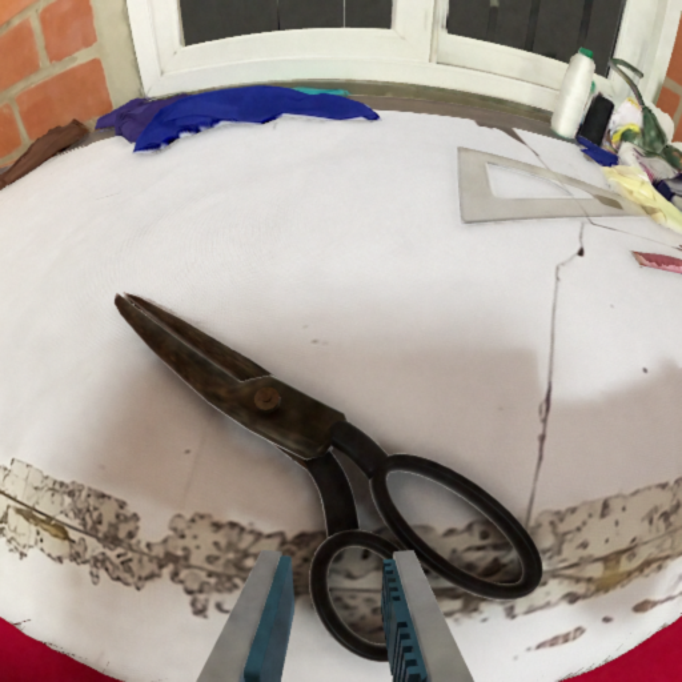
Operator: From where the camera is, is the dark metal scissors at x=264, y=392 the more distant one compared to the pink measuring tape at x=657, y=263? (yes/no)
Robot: No
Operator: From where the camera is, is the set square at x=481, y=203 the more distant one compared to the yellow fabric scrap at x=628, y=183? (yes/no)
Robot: No
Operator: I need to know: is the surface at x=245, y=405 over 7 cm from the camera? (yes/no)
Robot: Yes
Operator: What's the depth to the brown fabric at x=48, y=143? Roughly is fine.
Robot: 18 in
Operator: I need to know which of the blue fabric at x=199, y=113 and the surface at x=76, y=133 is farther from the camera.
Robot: The surface at x=76, y=133
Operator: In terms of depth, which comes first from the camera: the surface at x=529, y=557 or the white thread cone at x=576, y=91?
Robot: The surface at x=529, y=557
